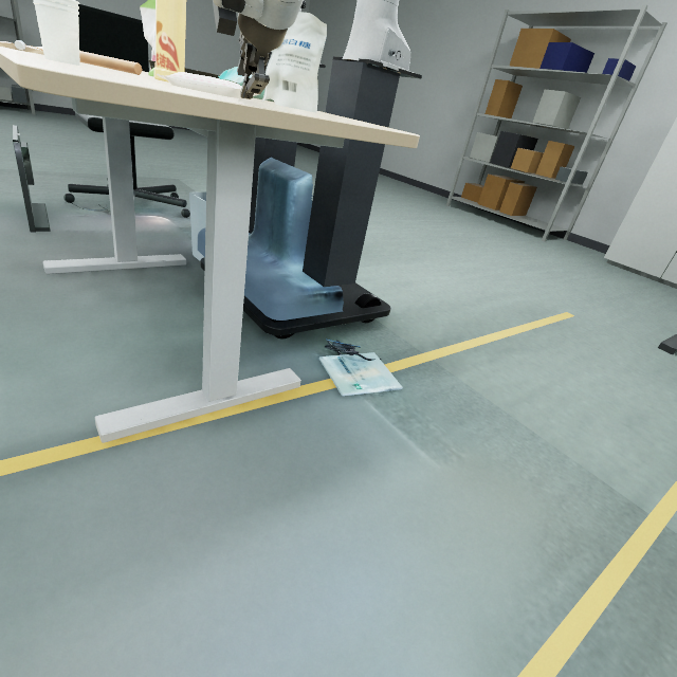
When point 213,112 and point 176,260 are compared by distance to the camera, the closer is point 213,112.
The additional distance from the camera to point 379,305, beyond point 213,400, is 0.62 m.
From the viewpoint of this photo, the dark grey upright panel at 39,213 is 2.10 m away.
